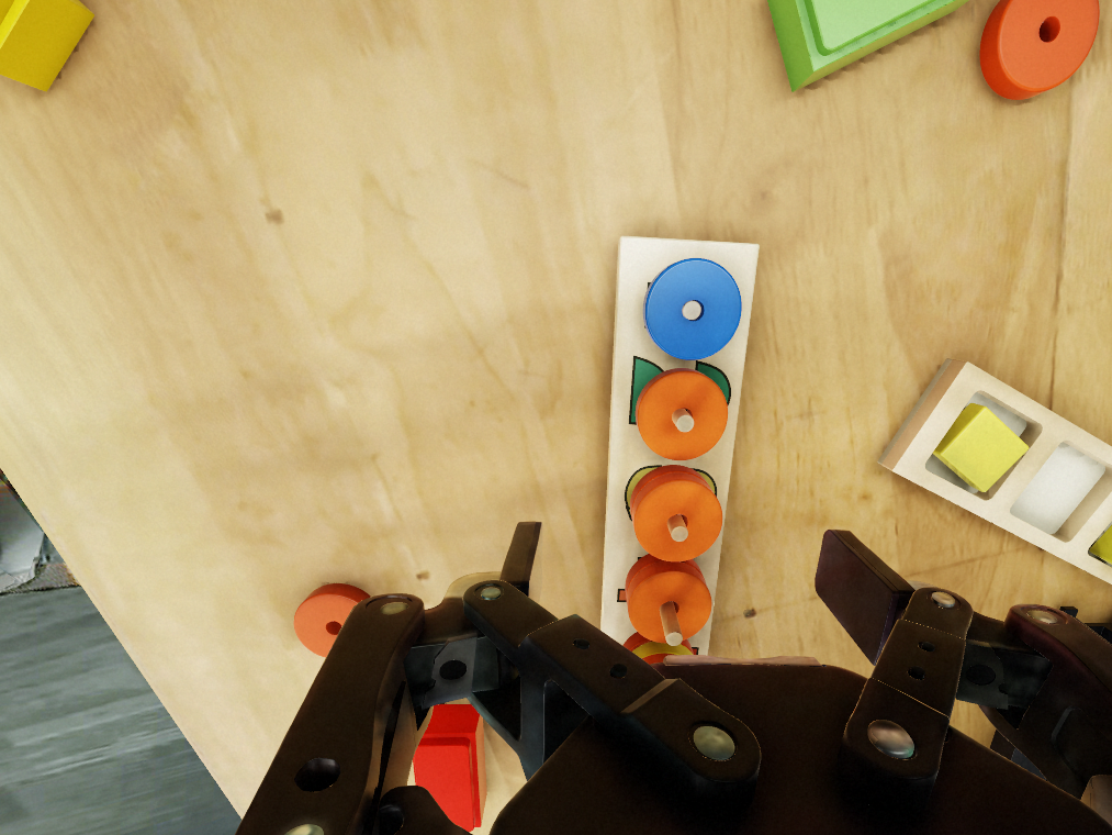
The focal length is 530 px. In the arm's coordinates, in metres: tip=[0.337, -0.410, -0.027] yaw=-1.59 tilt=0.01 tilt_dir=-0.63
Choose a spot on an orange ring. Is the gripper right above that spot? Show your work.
Orange ring: at (651, 414)
Where the gripper would land: (657, 493)
Gap right in the image ~ -0.004 m
Gap up in the image ~ 0.029 m
Image right, in the arm's axes = (cos(yaw), sin(yaw)) = (cos(-1.59), sin(-1.59)) = (-0.019, -1.000)
Image up, in the arm's axes = (-sin(yaw), cos(yaw)) = (1.000, -0.019)
Move = gap right * image right + gap up * image up = -0.004 * (-0.019, -1.000) + 0.029 * (1.000, -0.019) = (0.029, 0.003) m
Goal = tip + move = (0.337, -0.410) + (0.029, 0.003) = (0.366, -0.407) m
Length of the move = sqrt(0.029**2 + 0.003**2) = 0.029 m
Lined up (within 0.02 m)? 0.029 >= 0.02, so no
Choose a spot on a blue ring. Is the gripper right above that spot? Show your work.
Blue ring: at (660, 305)
Where the gripper would land: (657, 493)
Gap right in the image ~ -0.003 m
Gap up in the image ~ 0.070 m
Image right, in the arm's axes = (cos(yaw), sin(yaw)) = (cos(-1.59), sin(-1.59)) = (-0.019, -1.000)
Image up, in the arm's axes = (-sin(yaw), cos(yaw)) = (1.000, -0.019)
Move = gap right * image right + gap up * image up = -0.003 * (-0.019, -1.000) + 0.070 * (1.000, -0.019) = (0.070, 0.002) m
Goal = tip + move = (0.337, -0.410) + (0.070, 0.002) = (0.407, -0.408) m
Length of the move = sqrt(0.070**2 + 0.002**2) = 0.070 m
Lined up (within 0.02 m)? 0.070 >= 0.02, so no
